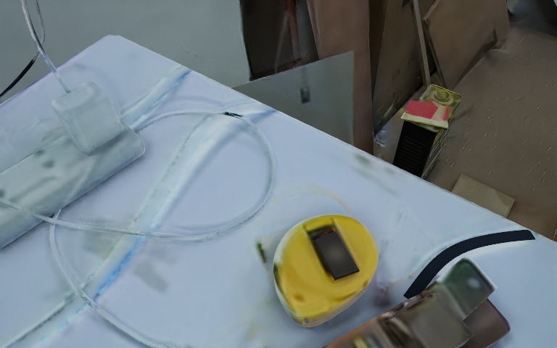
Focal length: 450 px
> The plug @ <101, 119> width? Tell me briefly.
Close to 3.7 centimeters.
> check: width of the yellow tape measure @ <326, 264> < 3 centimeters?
no
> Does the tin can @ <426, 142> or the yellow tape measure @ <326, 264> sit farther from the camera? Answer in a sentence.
The tin can is farther.
